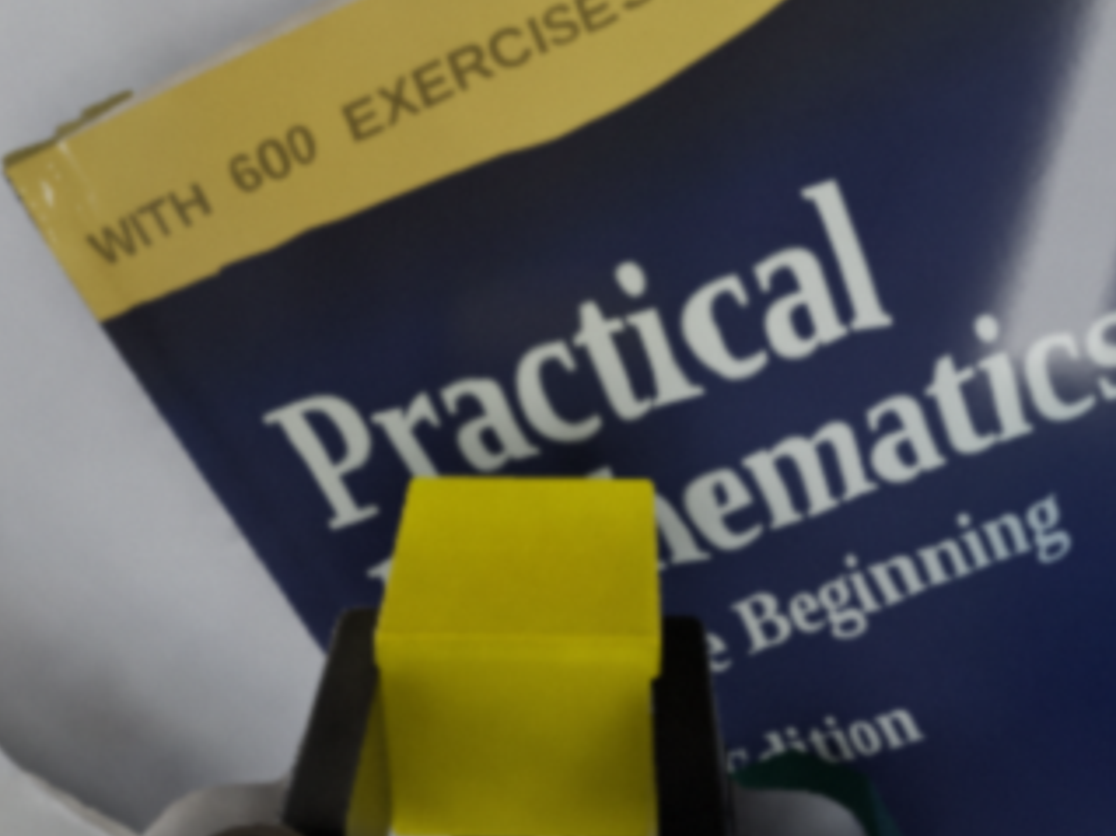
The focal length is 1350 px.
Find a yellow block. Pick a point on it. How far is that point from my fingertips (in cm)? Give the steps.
Where the fingertips would meet: pixel (525, 683), depth ≈ 15.8 cm
Yellow block: pixel (488, 666), depth ≈ 14.0 cm
Forward = object depth − fingertip depth = 14.0 − 15.8 = -1.8 cm
Right of the fingertips ≈ -0.3 cm
Down from the fingertips ≈ -0.6 cm
Distance = √(forward² + right² + down²) = √((-1.8)² + (-0.3)² + (-0.6)²) = 1.9 cm
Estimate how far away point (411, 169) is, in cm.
16.7
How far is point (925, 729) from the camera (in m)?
0.20
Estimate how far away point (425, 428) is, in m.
0.18
